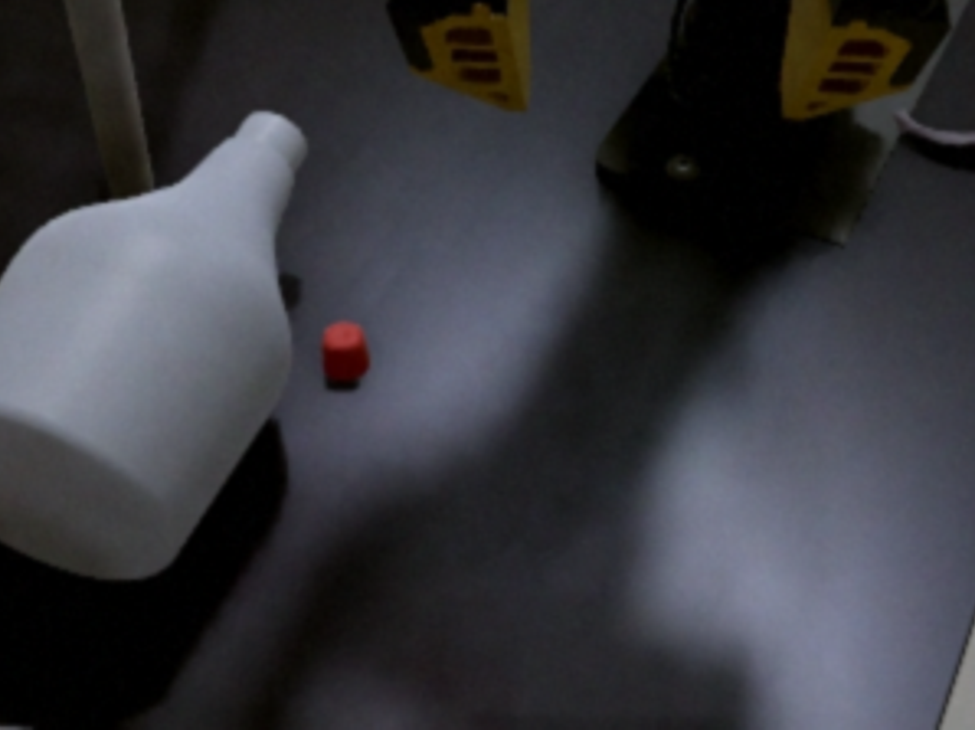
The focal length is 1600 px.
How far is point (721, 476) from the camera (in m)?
0.51
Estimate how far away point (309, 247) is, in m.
0.59
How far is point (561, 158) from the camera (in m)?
0.63
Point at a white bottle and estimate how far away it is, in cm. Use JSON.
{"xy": [148, 378], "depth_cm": 44.4}
